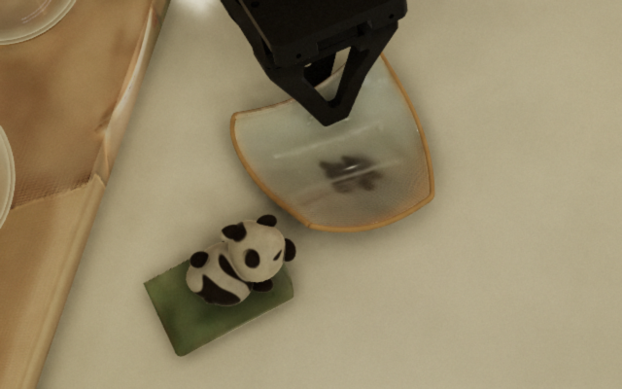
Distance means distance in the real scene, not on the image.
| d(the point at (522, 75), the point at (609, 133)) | 58 mm |
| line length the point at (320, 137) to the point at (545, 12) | 154 mm |
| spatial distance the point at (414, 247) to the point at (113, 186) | 166 mm |
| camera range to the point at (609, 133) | 576 mm |
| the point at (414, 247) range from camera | 555 mm |
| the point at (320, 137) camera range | 566 mm |
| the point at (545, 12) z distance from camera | 602 mm |
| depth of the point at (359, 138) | 568 mm |
